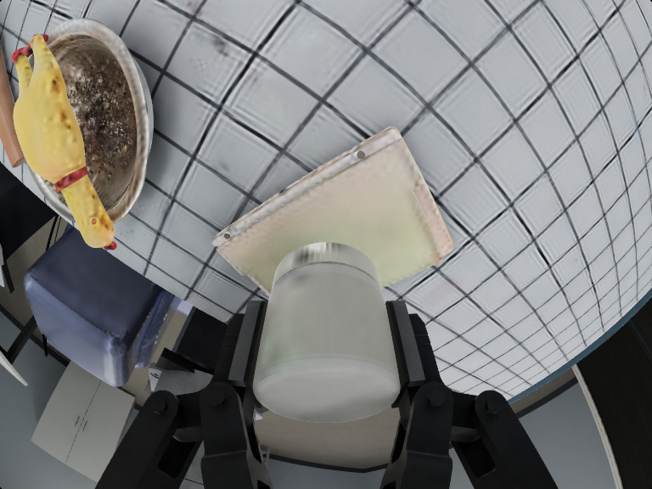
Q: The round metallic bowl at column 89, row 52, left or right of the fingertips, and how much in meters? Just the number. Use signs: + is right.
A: -0.145
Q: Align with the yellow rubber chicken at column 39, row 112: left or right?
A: left
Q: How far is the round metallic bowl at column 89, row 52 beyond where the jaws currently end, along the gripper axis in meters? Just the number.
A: 0.078
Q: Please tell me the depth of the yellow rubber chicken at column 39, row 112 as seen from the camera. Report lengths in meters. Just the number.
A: 0.073
